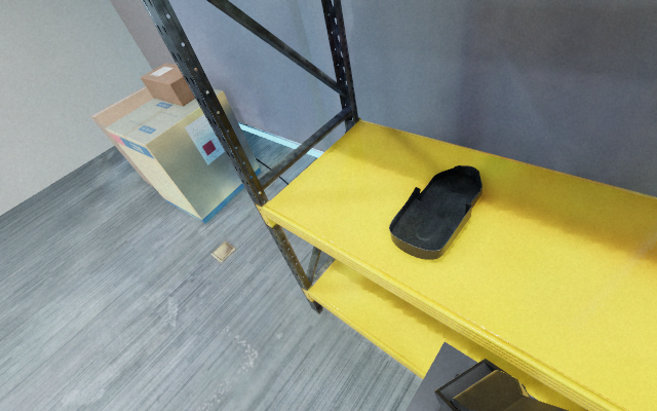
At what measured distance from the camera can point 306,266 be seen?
1.685 metres

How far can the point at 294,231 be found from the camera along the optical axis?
0.890 meters

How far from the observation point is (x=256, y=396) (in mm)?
1301

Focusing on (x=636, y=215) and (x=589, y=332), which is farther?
(x=636, y=215)

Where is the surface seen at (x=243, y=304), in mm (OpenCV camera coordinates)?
(-434, 507, 1606)

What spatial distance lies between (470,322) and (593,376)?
7.44 inches

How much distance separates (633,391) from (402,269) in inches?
15.75

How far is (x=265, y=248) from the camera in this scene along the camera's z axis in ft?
6.010

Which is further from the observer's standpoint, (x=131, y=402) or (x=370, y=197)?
(x=131, y=402)

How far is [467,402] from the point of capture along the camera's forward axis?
1.157ft

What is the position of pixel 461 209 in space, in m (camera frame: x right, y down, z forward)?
(0.326, 0.009, 0.769)

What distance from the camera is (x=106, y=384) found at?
1.467 m

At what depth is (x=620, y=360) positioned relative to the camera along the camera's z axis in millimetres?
512

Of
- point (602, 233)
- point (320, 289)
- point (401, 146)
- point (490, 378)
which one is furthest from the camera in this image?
point (320, 289)

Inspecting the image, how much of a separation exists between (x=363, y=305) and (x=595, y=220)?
31.05 inches

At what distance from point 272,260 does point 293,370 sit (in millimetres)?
600

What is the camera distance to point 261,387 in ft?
4.327
